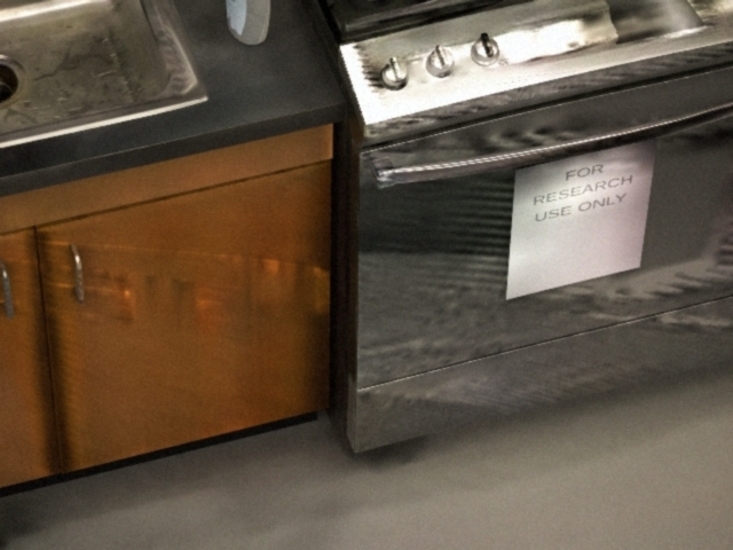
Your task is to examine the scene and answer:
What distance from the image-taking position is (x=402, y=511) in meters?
4.87

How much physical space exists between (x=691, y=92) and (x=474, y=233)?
1.290 ft

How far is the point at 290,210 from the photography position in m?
4.46

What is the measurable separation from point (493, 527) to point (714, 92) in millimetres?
861

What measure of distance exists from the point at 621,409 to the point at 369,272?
2.345 feet

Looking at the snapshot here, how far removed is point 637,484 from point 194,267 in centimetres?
90.7

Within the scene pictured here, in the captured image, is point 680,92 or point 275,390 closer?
point 680,92

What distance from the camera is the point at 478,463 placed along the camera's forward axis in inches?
194.37

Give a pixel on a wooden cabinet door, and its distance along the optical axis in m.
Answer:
(151,332), 4.564 m

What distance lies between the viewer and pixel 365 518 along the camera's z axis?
4859 millimetres

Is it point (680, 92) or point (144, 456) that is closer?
point (680, 92)

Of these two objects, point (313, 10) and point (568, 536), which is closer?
point (313, 10)

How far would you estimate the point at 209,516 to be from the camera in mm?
4857

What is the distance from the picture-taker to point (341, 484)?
16.090 ft

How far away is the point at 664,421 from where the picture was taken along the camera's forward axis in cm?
500.3

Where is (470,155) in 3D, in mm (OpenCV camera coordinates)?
(154, -177, 4374)

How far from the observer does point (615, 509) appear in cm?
487.9

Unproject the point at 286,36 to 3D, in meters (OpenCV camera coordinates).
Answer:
(-0.118, -0.353, 4.367)
